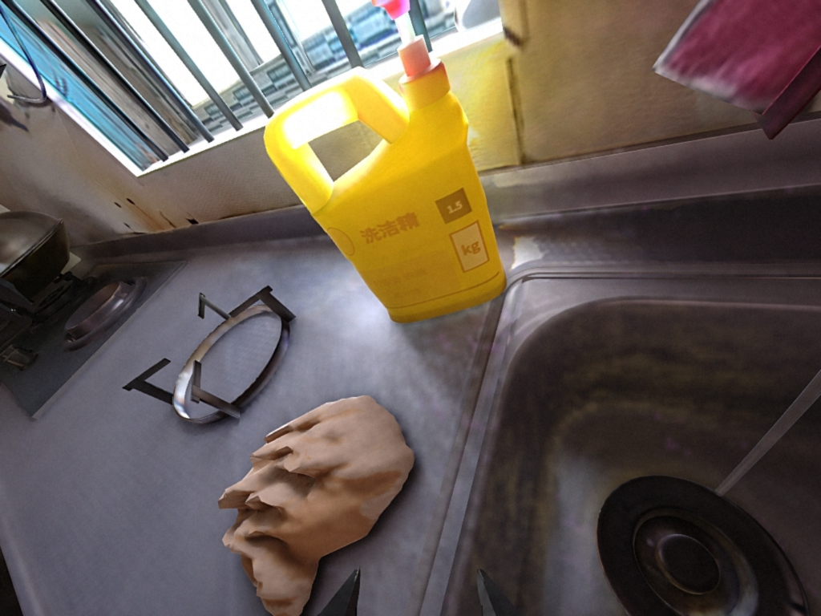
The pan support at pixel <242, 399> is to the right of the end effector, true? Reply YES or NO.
NO
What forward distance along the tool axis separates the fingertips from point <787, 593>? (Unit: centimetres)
15.3 cm
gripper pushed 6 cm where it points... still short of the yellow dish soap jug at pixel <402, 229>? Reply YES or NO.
YES
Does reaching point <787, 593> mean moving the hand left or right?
right
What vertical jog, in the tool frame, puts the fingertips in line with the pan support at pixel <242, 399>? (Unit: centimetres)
1.7 cm up
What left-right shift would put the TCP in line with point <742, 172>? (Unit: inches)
11.7 in to the right
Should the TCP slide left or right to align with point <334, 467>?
left
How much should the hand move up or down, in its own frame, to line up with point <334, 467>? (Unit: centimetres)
1.0 cm down
